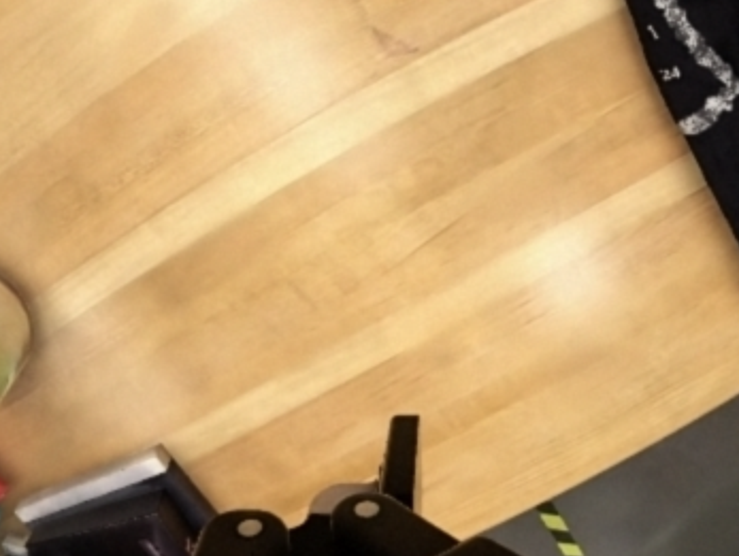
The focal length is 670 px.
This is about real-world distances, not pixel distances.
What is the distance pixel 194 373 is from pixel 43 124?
0.621 ft

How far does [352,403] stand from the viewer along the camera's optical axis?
448mm

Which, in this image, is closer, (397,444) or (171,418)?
(397,444)

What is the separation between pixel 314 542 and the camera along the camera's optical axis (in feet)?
0.344

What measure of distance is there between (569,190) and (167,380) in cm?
29.2

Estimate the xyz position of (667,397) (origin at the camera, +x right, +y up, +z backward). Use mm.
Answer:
(218, -89, -454)

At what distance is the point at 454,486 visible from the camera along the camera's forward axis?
477mm

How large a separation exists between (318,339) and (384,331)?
0.043 m

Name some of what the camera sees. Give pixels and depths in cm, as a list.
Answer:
- book (111,478): 44.8 cm

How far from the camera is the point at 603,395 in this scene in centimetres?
45.2

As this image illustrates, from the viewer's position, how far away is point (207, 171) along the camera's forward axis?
15.35 inches

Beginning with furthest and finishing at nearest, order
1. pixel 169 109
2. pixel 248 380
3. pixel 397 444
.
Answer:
pixel 248 380 → pixel 169 109 → pixel 397 444

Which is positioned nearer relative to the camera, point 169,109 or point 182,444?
point 169,109

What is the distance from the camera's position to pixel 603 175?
0.394m

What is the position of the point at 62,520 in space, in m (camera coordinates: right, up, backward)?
(-0.237, -0.183, -0.455)

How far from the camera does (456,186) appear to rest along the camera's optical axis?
396 mm

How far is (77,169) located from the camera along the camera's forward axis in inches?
15.24

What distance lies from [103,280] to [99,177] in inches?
2.64
